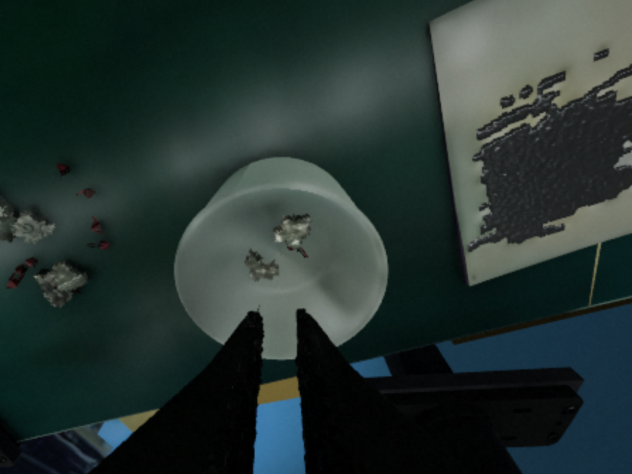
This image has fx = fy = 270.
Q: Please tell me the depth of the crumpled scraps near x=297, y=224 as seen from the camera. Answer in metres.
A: about 0.125 m
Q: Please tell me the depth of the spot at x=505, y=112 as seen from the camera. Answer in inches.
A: about 6.1 in
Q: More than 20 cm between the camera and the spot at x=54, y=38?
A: no
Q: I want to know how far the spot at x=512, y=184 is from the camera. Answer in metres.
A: about 0.175 m
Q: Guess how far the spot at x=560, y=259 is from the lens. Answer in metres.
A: about 0.210 m
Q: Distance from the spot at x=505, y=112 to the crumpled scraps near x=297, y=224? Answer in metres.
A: about 0.120 m
